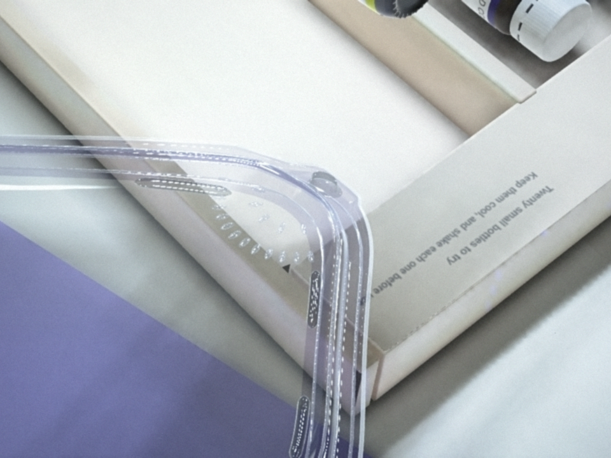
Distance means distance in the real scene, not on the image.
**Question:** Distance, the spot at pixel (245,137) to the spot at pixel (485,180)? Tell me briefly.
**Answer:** Around 7.9 centimetres.

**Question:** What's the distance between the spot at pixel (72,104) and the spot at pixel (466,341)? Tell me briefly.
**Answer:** Around 13.1 centimetres, point to point.

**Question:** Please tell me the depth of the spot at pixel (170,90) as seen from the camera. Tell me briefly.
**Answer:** The depth is 52.4 centimetres.

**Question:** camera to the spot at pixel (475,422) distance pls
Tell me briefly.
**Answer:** Estimated at 46.1 centimetres.

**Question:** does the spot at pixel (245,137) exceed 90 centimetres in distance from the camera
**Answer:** No

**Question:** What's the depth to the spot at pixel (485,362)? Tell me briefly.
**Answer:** 47.2 centimetres, roughly.

